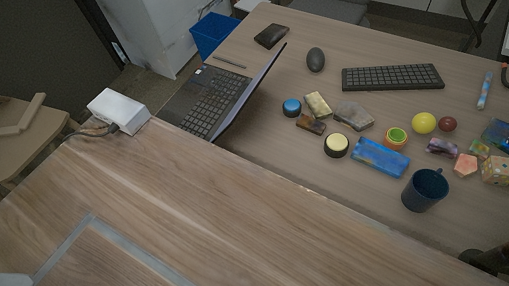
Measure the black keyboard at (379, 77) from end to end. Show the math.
Real size ≈ 29.1 cm
Opposite edges: (341, 78), (440, 76)
Apparent size = sqrt((440 - 341)^2 + (78 - 76)^2) = 99 px
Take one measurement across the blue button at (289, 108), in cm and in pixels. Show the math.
Real size ≈ 5.7 cm
Opposite edges: (282, 108), (301, 108)
Apparent size = 301 - 282 = 19 px
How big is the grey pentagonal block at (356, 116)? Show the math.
Real size ≈ 11.4 cm
Opposite edges: (337, 106), (373, 125)
Apparent size = sqrt((373 - 337)^2 + (125 - 106)^2) = 41 px
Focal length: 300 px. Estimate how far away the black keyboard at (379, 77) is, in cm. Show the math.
Depth = focal length * real size / apparent size = 300 * 29.1 / 99 = 88.2 cm
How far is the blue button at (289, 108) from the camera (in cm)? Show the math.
Depth = focal length * real size / apparent size = 300 * 5.7 / 19 = 90.0 cm
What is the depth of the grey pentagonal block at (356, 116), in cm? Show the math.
Depth = focal length * real size / apparent size = 300 * 11.4 / 41 = 83.4 cm
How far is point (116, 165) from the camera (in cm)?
68.5
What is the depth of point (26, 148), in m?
1.314
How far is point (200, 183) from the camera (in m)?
0.635
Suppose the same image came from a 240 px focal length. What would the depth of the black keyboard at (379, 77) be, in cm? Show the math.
Depth = focal length * real size / apparent size = 240 * 29.1 / 99 = 70.5 cm
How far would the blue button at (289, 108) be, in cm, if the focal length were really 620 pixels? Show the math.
Depth = focal length * real size / apparent size = 620 * 5.7 / 19 = 186.0 cm
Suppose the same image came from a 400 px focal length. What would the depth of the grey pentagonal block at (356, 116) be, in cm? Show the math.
Depth = focal length * real size / apparent size = 400 * 11.4 / 41 = 111.2 cm
